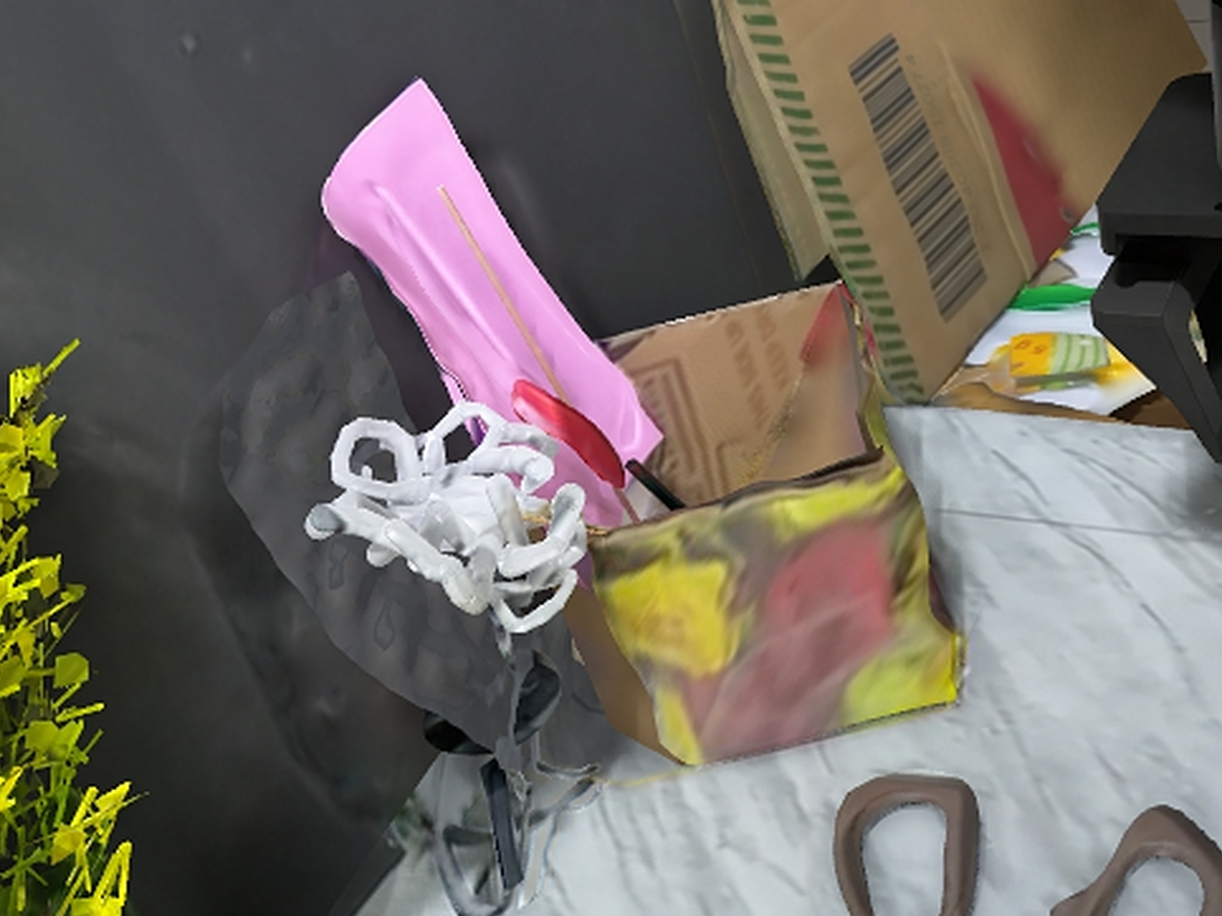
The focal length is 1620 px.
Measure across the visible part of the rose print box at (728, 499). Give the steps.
Physical span: about 14.9 cm
Edge pixels: (684, 319), (788, 743)
Apparent span = sqrt((788 - 684)^2 + (743 - 319)^2) = 437 px
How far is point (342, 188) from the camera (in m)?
0.480
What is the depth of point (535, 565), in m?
0.431
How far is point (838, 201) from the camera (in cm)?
65.1
